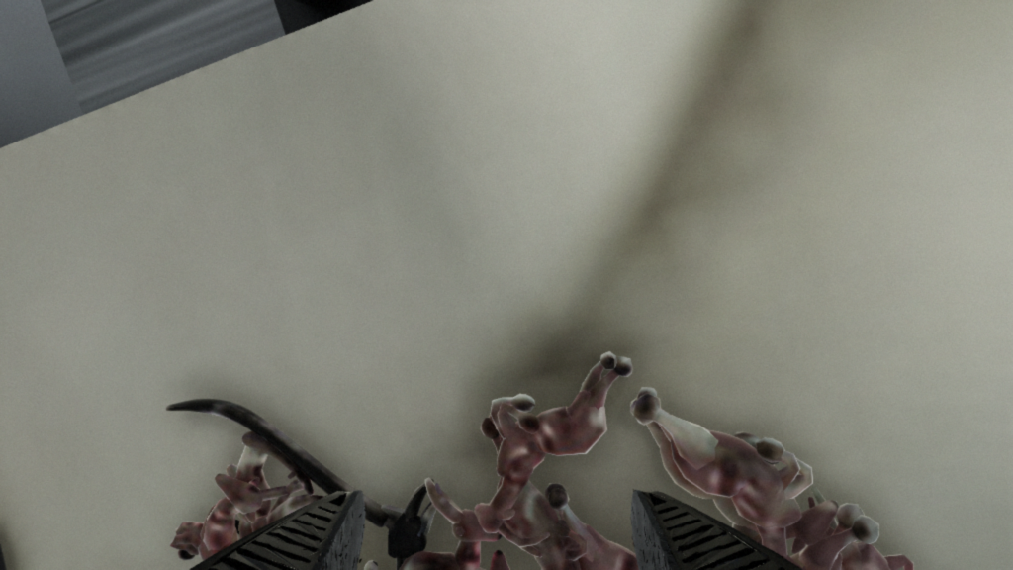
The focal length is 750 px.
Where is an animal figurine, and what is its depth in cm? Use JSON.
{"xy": [511, 465], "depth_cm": 18.6}
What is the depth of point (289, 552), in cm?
13.0
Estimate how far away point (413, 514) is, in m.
0.198
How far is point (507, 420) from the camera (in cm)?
18.6
